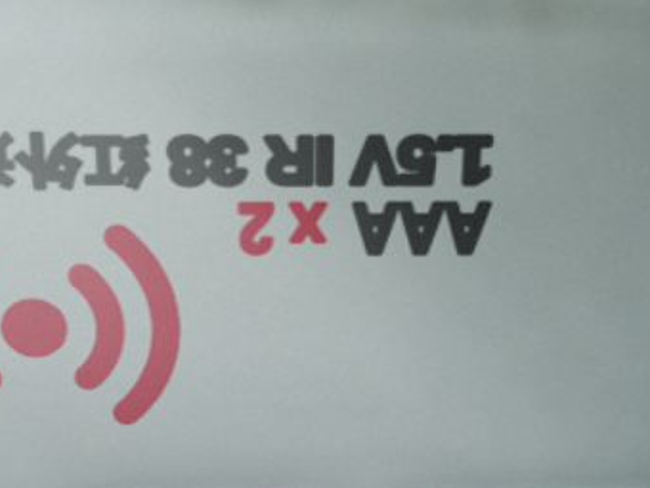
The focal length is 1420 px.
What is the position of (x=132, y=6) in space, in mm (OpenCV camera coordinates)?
(-7, -9, 51)

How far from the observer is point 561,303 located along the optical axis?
0.186 ft

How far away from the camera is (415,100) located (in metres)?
0.053

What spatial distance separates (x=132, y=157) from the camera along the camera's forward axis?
5.3cm

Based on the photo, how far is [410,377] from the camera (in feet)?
0.189

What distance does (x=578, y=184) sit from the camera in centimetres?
5.5

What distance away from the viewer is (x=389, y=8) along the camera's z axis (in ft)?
0.169

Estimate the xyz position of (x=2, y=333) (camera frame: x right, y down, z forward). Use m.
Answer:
(-0.013, 0.004, 0.056)

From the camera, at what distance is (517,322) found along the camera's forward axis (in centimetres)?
5.7

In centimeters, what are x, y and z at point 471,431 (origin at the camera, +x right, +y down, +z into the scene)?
(0.6, 0.8, 5.9)

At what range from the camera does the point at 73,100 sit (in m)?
0.053

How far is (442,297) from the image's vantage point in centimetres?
5.6

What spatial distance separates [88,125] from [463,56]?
14mm
